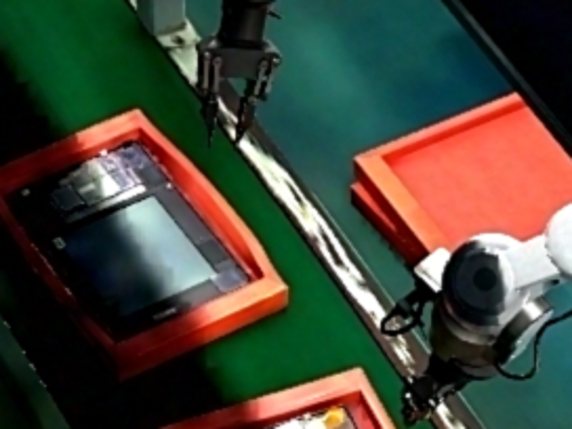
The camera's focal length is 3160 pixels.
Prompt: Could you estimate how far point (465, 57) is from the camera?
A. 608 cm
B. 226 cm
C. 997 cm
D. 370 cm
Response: D.

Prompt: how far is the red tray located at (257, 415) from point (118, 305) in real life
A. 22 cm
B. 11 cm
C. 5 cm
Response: A.

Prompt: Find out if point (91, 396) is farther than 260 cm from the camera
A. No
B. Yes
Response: B.

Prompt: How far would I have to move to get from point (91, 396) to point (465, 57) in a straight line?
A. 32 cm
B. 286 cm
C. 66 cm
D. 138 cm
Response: C.

